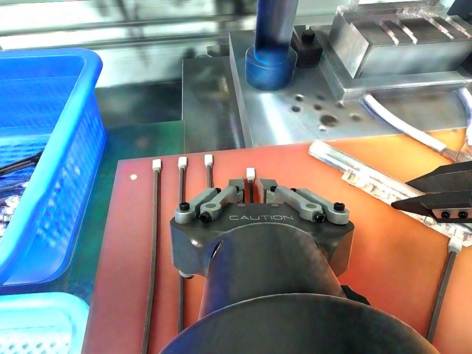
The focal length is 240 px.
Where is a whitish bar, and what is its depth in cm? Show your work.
Pixel: (363, 176)
Edges: (358, 187), (369, 166)
Size in the image = √((369 - 358)² + (187 - 166)²) = 24 px
Actual size ≈ 2.4 cm
Depth = focal length · actual size / size in the image = 240 · 2.4 / 24 = 24.0 cm
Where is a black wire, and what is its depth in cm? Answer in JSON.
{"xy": [434, 316], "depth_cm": 16.5}
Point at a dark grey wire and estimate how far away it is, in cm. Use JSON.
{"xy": [152, 279], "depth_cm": 18.2}
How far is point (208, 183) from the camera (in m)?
0.230
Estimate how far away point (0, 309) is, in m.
0.206
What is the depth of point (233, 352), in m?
0.035
